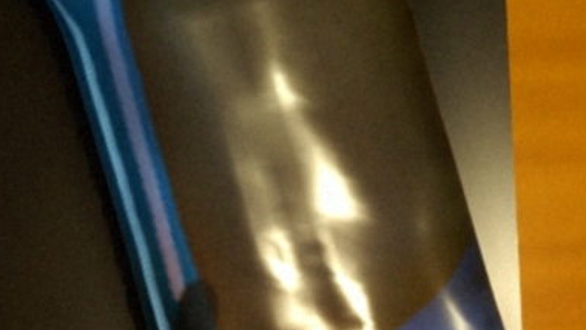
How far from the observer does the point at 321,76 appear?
0.553 feet

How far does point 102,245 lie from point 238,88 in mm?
31

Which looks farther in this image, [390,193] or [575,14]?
[575,14]

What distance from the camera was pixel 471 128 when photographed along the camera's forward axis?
0.19m

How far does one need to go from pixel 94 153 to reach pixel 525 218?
2.624 feet

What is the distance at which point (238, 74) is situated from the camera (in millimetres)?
167

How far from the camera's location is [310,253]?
6.57 inches

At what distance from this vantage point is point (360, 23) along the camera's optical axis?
0.559ft

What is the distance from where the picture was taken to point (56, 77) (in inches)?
7.17

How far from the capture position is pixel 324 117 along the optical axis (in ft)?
0.55

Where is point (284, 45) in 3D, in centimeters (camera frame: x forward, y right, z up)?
(16.8, -0.1, 1.5)

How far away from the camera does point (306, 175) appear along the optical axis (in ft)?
0.55

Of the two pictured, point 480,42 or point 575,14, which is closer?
point 480,42

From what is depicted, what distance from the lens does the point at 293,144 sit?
0.17 m

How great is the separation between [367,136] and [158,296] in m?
0.03

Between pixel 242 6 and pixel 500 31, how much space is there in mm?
40

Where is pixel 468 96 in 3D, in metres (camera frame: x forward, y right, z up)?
(0.187, 0.024, 0.009)

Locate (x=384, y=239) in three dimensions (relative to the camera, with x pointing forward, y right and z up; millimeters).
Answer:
(169, 11, -9)

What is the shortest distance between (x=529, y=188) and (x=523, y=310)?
8.4 centimetres
